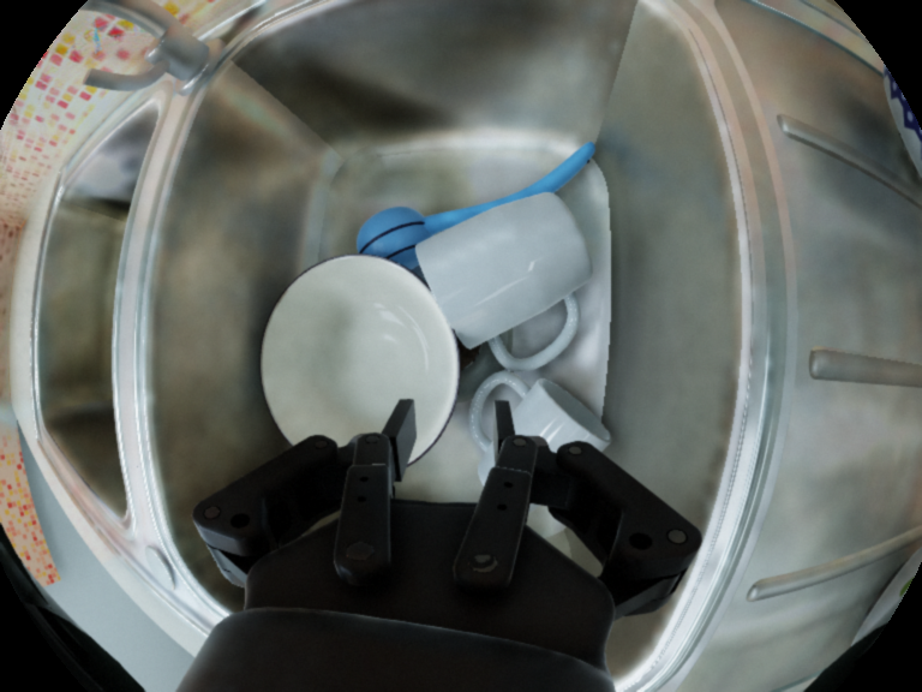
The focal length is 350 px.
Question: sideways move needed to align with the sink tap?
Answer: left by 187 millimetres

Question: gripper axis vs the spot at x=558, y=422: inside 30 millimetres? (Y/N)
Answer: N

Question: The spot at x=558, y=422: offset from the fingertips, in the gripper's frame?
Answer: right by 60 millimetres, down by 20 millimetres and forward by 36 millimetres

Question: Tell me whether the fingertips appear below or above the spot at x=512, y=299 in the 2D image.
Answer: below

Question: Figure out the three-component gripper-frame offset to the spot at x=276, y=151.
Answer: left by 152 millimetres, up by 169 millimetres and forward by 102 millimetres

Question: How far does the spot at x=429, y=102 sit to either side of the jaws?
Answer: left by 29 millimetres

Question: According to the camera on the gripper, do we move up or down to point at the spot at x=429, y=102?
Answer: up

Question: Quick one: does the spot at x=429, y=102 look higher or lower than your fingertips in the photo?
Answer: higher

